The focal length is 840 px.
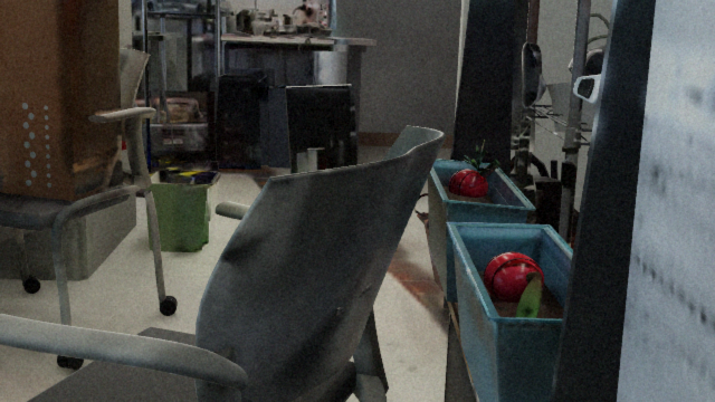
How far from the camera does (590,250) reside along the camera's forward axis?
507 millimetres

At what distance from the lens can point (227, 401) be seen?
775mm

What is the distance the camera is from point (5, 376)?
2140 millimetres

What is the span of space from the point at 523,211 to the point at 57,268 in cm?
153.7

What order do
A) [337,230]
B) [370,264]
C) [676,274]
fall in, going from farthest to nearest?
[370,264]
[337,230]
[676,274]

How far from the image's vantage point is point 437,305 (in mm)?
2777

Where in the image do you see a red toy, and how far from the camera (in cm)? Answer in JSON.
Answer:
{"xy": [525, 276], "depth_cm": 71.1}

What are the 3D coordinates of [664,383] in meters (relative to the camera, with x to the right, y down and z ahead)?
(0.164, 0.098, 0.449)

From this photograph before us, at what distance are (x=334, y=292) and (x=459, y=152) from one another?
1.351 ft

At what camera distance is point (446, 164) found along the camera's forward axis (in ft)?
3.77

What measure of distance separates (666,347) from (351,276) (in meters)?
0.43

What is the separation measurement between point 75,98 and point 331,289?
1.51 meters

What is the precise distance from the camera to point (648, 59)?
1.579 ft

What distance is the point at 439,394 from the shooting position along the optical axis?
2.13 meters

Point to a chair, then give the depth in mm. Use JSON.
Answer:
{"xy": [248, 332], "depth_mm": 795}

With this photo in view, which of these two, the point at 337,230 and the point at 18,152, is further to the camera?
the point at 18,152

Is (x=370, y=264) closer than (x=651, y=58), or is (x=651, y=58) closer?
(x=651, y=58)

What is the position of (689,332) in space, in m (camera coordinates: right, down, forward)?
(0.165, 0.065, 0.417)

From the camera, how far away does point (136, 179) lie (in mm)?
2425
